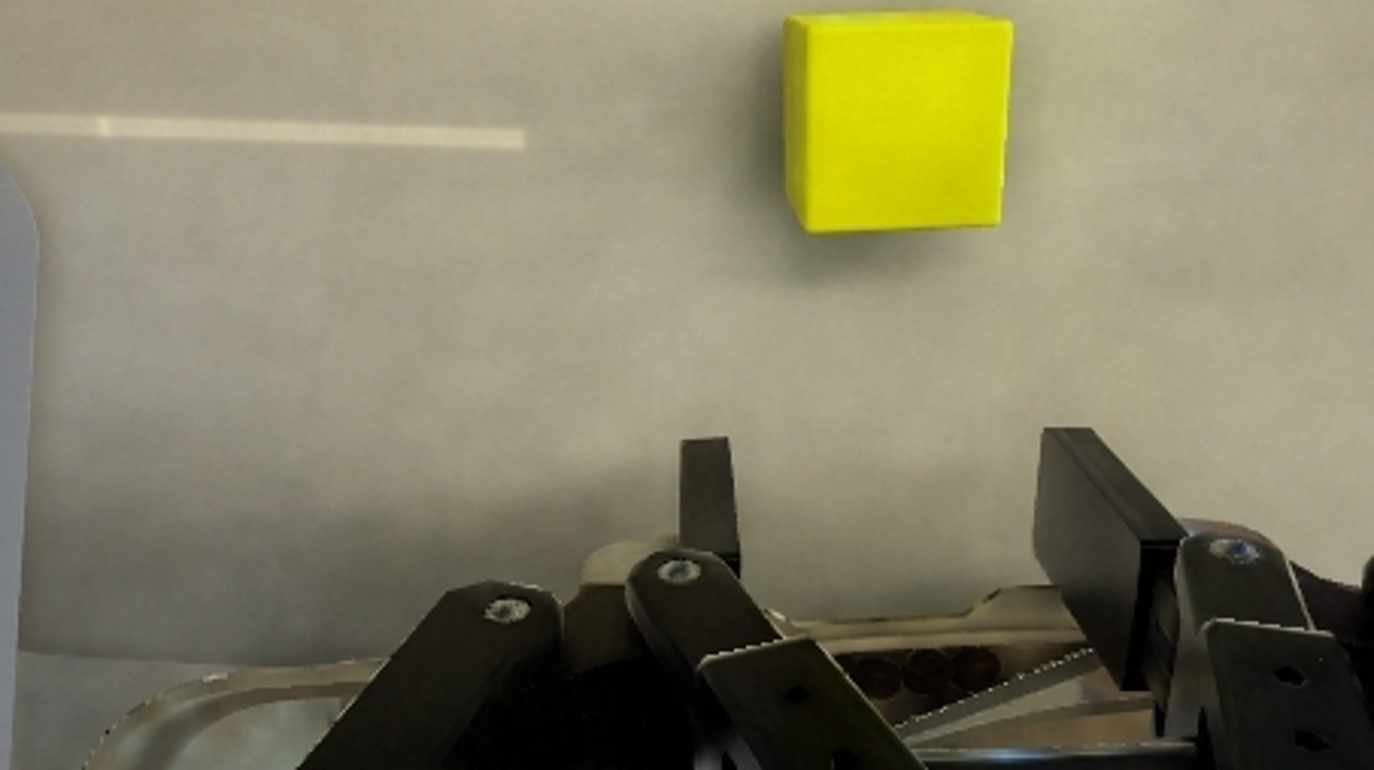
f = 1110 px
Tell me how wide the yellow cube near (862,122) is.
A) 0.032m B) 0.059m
A
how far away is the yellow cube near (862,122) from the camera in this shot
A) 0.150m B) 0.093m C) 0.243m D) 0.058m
A
